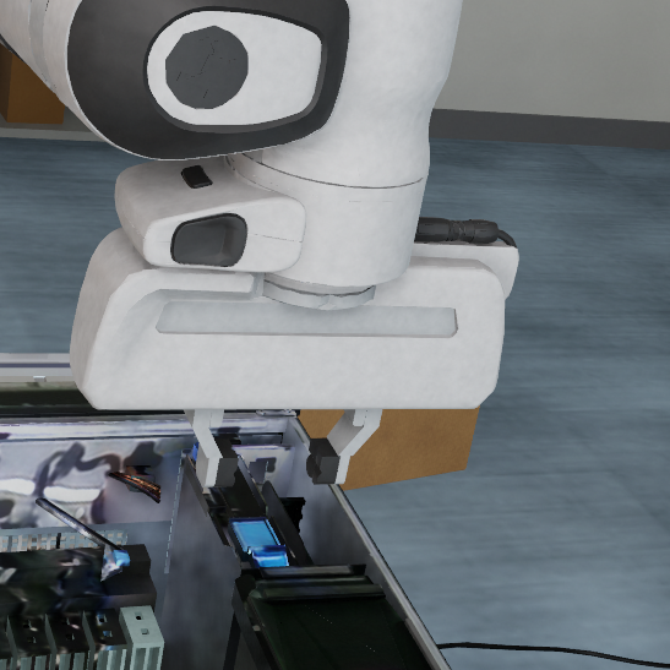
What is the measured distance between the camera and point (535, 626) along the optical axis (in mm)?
2571

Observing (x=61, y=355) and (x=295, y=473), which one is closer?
(x=295, y=473)

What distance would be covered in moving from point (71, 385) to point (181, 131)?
30.8 centimetres

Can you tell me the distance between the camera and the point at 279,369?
0.723 m

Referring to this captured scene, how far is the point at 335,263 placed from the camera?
0.678 metres

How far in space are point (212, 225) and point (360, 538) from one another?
8.03 inches

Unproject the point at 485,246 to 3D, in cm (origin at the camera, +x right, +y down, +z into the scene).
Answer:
(7.0, -4.1, 74.6)

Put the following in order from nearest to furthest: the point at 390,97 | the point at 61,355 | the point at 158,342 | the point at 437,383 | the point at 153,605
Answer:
the point at 390,97
the point at 158,342
the point at 437,383
the point at 153,605
the point at 61,355

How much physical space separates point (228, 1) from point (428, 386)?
0.236 metres

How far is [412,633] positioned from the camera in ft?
2.384

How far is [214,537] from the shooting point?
802 mm

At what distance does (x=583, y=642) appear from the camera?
8.372 feet

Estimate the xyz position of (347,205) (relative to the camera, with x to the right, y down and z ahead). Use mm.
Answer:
(5, -54, 667)

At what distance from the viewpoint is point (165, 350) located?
70.0cm

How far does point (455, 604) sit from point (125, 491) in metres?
1.770

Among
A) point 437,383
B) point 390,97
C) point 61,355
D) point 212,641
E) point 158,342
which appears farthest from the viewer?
point 61,355

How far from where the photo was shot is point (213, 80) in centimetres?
60.1

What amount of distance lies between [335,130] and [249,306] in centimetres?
9.6

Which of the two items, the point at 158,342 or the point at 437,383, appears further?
the point at 437,383

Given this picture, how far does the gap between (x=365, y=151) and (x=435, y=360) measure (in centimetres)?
12.8

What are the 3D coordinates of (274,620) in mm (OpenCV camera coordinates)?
(-27, 129, 727)

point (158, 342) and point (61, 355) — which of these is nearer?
point (158, 342)

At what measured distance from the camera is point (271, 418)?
0.888 m
